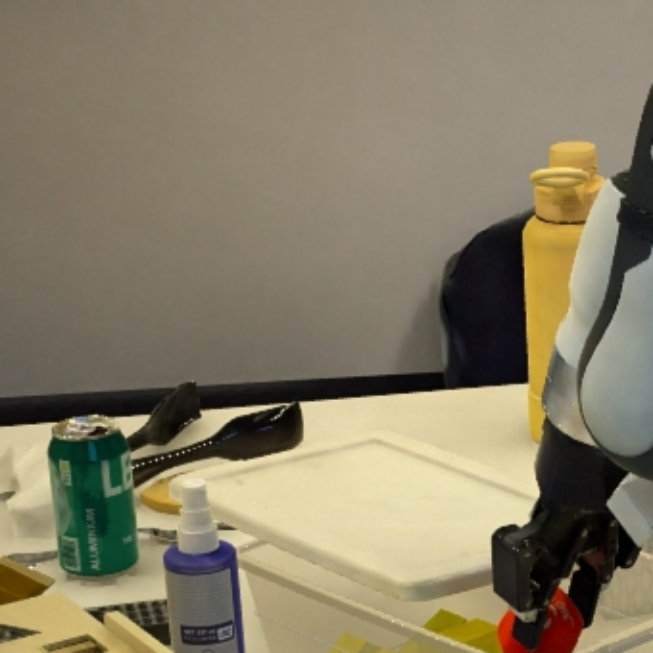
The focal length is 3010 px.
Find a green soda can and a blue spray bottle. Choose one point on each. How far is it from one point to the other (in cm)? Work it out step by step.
Green soda can: pixel (104, 517), depth ≈ 238.2 cm
Blue spray bottle: pixel (189, 571), depth ≈ 205.9 cm
Gap in the image plane ≈ 12.0 cm
Depth gap = 238.2 - 205.9 = 32.3 cm
Straight-line distance = sqrt(gap in the image plane^2 + depth gap^2) = sqrt(12.0^2 + 32.3^2) = 34.5 cm
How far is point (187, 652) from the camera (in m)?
2.084
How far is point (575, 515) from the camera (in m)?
1.953
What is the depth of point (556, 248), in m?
2.596
